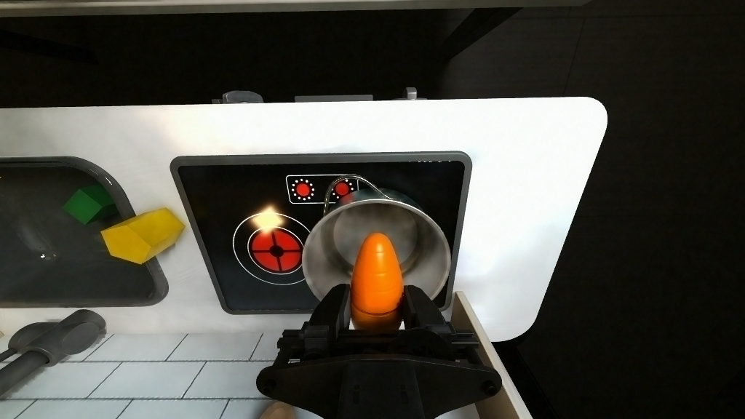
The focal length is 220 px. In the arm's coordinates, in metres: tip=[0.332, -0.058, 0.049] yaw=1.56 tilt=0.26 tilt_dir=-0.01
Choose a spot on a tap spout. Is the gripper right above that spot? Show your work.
Tap spout: pixel (13, 374)
Where the gripper would land: (376, 284)
Gap right in the picture ≈ -0.353 m
Gap up in the picture ≈ -0.113 m
Picture right, in the arm's axes = (cos(yaw), sin(yaw)) = (cos(1.56), sin(1.56)) = (0.011, 1.000)
Picture up, in the arm's axes = (-sin(yaw), cos(yaw)) = (-1.000, 0.011)
Move = gap right × picture right + gap up × picture up = -0.353 × (0.011, 1.000) + (-0.113) × (-1.000, 0.011) = (0.109, -0.354) m
New position = tip + move = (0.332, -0.058) + (0.109, -0.354) = (0.441, -0.412) m
Length of the move = √(0.109² + (-0.354)²) = 0.370 m
Lined up (within 0.02 m)? 0.370 ≥ 0.02, so no
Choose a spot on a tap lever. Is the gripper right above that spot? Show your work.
Tap lever: pixel (10, 351)
Where the gripper would land: (376, 284)
Gap right in the picture ≈ -0.394 m
Gap up in the picture ≈ -0.115 m
Picture right, in the arm's axes = (cos(yaw), sin(yaw)) = (cos(1.56), sin(1.56)) = (0.011, 1.000)
Picture up, in the arm's axes = (-sin(yaw), cos(yaw)) = (-1.000, 0.011)
Move = gap right × picture right + gap up × picture up = -0.394 × (0.011, 1.000) + (-0.115) × (-1.000, 0.011) = (0.111, -0.395) m
New position = tip + move = (0.332, -0.058) + (0.111, -0.395) = (0.443, -0.453) m
Length of the move = √(0.111² + (-0.395)²) = 0.410 m
Lined up (within 0.02 m)? 0.410 ≥ 0.02, so no
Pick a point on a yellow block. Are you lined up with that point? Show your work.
Yellow block: pixel (137, 245)
Where the gripper would land: (376, 284)
Gap right in the picture ≈ -0.207 m
Gap up in the picture ≈ 0.015 m
Picture right, in the arm's axes = (cos(yaw), sin(yaw)) = (cos(1.56), sin(1.56)) = (0.011, 1.000)
Picture up, in the arm's axes = (-sin(yaw), cos(yaw)) = (-1.000, 0.011)
Move = gap right × picture right + gap up × picture up = -0.207 × (0.011, 1.000) + 0.015 × (-1.000, 0.011) = (-0.017, -0.207) m
New position = tip + move = (0.332, -0.058) + (-0.017, -0.207) = (0.315, -0.265) m
Length of the move = √((-0.017)² + (-0.207)²) = 0.208 m
Lined up (within 0.02 m)? 0.208 ≥ 0.02, so no
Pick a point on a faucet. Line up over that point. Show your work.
Faucet: pixel (85, 334)
Where the gripper would land: (376, 284)
Gap right in the picture ≈ -0.340 m
Gap up in the picture ≈ -0.118 m
Picture right, in the arm's axes = (cos(yaw), sin(yaw)) = (cos(1.56), sin(1.56)) = (0.011, 1.000)
Picture up, in the arm's axes = (-sin(yaw), cos(yaw)) = (-1.000, 0.011)
Move = gap right × picture right + gap up × picture up = -0.340 × (0.011, 1.000) + (-0.118) × (-1.000, 0.011) = (0.114, -0.341) m
New position = tip + move = (0.332, -0.058) + (0.114, -0.341) = (0.446, -0.399) m
Length of the move = √(0.114² + (-0.341)²) = 0.360 m
Lined up to begin with (within 0.02 m)? 0.360 ≥ 0.02, so no
